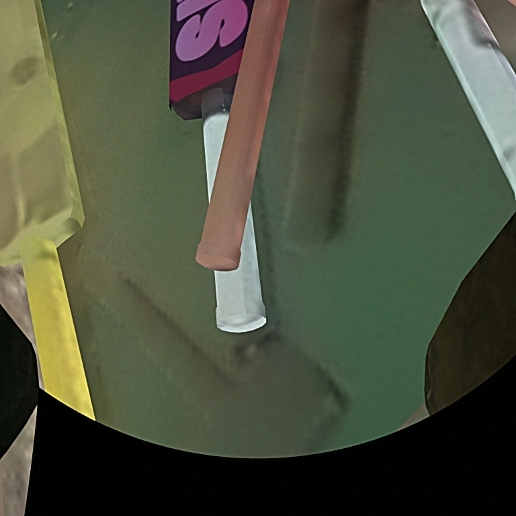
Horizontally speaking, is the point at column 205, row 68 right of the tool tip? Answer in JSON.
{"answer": false}
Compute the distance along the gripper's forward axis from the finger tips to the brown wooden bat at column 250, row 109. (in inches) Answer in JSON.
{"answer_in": 13.6}
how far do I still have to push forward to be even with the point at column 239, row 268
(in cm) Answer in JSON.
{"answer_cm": 30.7}
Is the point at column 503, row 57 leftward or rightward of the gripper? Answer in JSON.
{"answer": "right"}
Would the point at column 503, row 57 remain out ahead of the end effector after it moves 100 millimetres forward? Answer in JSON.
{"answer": true}
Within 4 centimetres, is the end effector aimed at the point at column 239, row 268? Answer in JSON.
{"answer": false}
